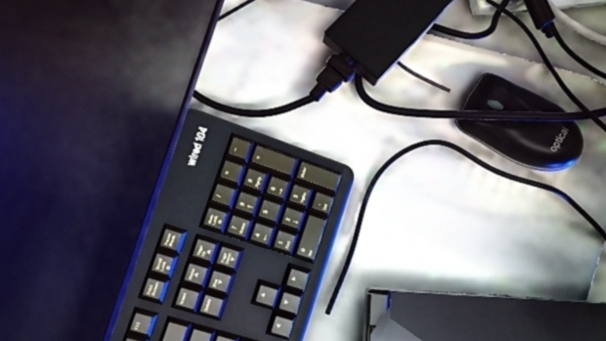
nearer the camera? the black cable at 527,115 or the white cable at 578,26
The black cable is the nearer one.
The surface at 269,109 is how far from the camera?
The surface at 269,109 sits about 44.9 cm away.
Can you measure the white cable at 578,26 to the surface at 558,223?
Estimated: 17.6 cm.
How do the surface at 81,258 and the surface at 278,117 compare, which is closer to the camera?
The surface at 81,258 is closer.
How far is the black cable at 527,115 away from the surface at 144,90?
They're about 28.8 cm apart.
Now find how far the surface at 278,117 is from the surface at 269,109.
Estimated: 2.9 cm.
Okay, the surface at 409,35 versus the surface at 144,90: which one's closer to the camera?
That's the surface at 144,90.
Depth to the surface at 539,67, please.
The depth is 47.1 cm.
